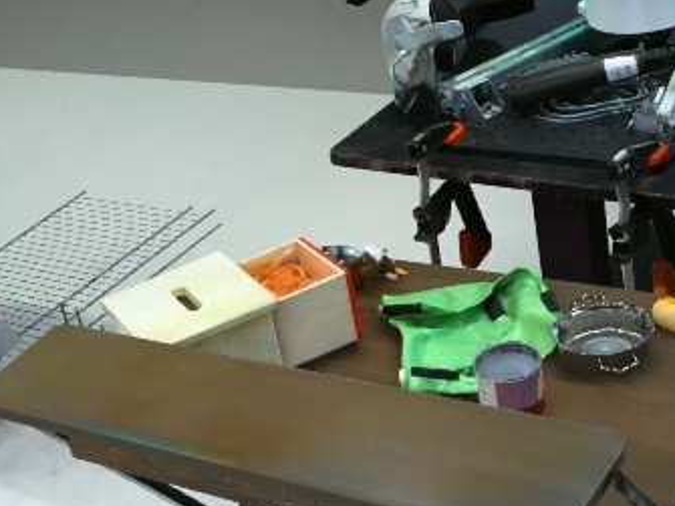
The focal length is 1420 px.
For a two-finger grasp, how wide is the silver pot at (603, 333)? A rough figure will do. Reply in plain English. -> Edge to edge, the silver pot at (603, 333) spans 0.1 meters.
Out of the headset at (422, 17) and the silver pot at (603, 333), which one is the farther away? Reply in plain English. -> Of the headset at (422, 17) and the silver pot at (603, 333), the one sitting further away is the headset.
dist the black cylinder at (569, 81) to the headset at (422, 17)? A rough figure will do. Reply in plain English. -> The actual distance between the black cylinder at (569, 81) and the headset at (422, 17) is close to 0.2 meters.
